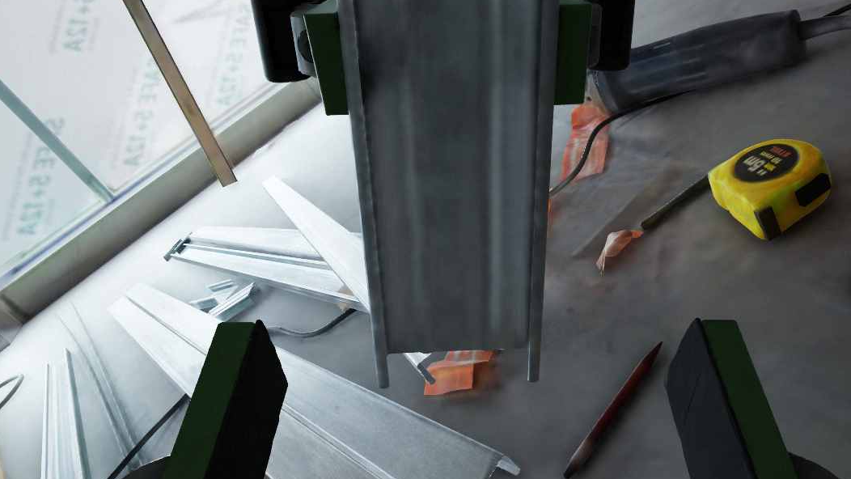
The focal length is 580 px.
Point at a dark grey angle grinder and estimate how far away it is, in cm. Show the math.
Location: (674, 74)
Edge pixels: (712, 24), (728, 80)
Apparent size = √((728 − 712)² + (80 − 24)²) = 58 px
Actual size ≈ 6.1 cm
Depth = focal length × actual size / apparent size = 580 × 6.1 / 58 = 61.0 cm
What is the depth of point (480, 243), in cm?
17.1
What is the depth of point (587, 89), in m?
0.683
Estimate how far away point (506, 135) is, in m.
0.157
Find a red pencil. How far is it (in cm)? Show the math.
Location: (632, 384)
Edge pixels: (565, 478), (662, 341)
Apparent size = √((662 − 565)² + (478 − 341)²) = 168 px
Actual size ≈ 10.4 cm
Depth = focal length × actual size / apparent size = 580 × 10.4 / 168 = 35.9 cm
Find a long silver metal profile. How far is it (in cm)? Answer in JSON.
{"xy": [284, 269], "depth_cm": 91.2}
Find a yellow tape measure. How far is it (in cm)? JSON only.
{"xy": [757, 176], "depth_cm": 40.3}
